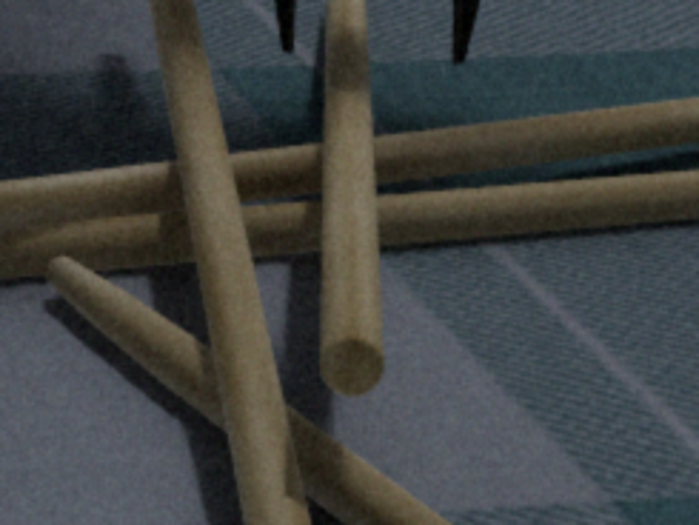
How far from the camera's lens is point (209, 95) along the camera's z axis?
378 millimetres

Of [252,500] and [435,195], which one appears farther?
[435,195]

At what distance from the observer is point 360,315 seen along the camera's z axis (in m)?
0.29

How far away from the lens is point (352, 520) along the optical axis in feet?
0.97

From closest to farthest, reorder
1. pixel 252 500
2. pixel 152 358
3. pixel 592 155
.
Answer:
pixel 252 500 → pixel 152 358 → pixel 592 155

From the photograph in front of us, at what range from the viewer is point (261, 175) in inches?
14.70

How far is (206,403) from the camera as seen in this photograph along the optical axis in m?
0.32

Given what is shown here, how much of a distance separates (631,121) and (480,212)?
0.03 metres

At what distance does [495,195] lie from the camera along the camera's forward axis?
37.7 cm

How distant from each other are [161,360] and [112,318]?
0.01 metres

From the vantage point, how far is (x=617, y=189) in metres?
0.38

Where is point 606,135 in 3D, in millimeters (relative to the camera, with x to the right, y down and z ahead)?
(27, -14, 400)

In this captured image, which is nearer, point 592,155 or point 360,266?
point 360,266

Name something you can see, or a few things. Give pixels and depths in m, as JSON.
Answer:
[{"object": "wooden chopstick", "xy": [352, 281], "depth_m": 0.303}]

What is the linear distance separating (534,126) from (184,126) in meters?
0.04

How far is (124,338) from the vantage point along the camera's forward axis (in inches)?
13.22

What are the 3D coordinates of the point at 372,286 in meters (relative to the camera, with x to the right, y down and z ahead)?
(0.002, 0.002, 0.304)
